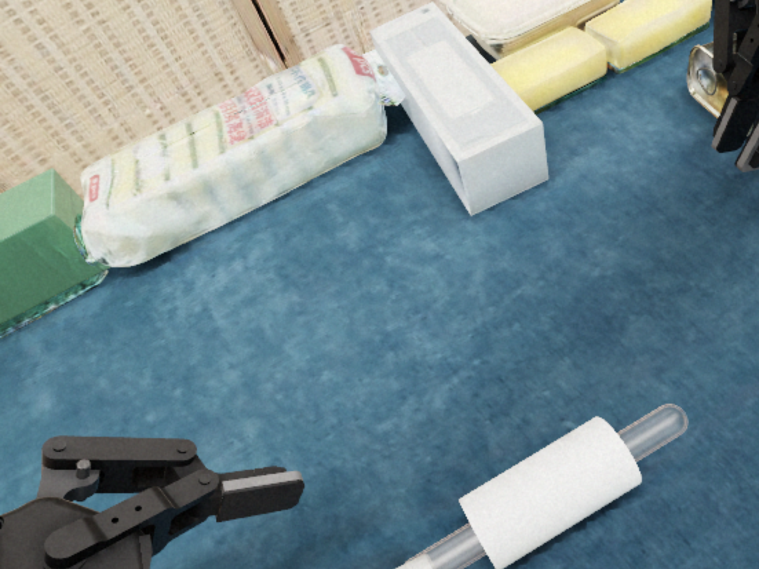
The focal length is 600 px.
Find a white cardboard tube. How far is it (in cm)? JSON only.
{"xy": [514, 504], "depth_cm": 33.5}
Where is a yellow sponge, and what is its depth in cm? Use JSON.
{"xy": [626, 46], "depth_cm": 57.7}
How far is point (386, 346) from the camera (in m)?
0.482
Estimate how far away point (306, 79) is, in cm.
61.1
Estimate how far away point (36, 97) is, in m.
0.842
